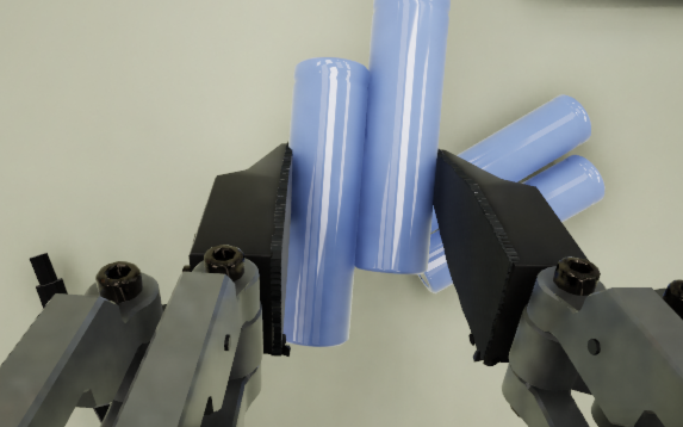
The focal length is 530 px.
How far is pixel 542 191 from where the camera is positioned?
17.5 cm

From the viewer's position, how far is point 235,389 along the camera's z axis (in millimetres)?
73

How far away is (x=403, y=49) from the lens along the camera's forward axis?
11.9cm

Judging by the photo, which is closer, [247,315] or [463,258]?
[247,315]

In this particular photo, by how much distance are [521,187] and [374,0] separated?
57mm

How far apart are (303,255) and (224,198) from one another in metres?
0.033

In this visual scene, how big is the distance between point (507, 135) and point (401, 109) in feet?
0.226

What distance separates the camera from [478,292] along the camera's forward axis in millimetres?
92

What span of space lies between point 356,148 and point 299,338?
1.77 inches

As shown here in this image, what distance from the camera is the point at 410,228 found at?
0.392 feet

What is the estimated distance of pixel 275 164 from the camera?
0.108 meters

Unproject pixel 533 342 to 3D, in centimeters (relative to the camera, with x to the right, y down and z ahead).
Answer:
(2.7, 1.8, 7.5)

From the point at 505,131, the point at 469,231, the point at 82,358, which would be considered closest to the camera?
the point at 82,358

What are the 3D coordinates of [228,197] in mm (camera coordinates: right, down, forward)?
(-20, -3, 91)

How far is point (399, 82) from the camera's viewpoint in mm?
119

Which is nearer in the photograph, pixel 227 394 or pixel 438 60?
pixel 227 394

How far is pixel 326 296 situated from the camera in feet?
0.387
